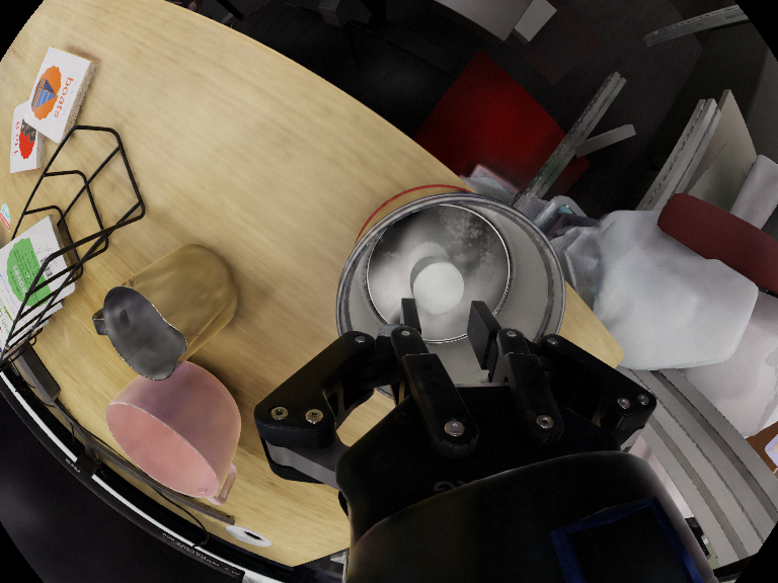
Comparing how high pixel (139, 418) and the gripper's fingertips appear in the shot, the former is lower.
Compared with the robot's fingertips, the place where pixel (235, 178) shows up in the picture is higher.
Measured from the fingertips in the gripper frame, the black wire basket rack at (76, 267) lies 29 cm left, 3 cm up and 1 cm forward.
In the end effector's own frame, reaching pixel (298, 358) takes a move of 11 cm left, 7 cm down and 6 cm forward.
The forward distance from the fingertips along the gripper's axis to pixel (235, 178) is 6 cm.
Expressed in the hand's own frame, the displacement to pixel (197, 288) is 16 cm left, 1 cm up and 1 cm forward.
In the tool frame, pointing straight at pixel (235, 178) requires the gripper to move up.
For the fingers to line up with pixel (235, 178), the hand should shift 14 cm left.
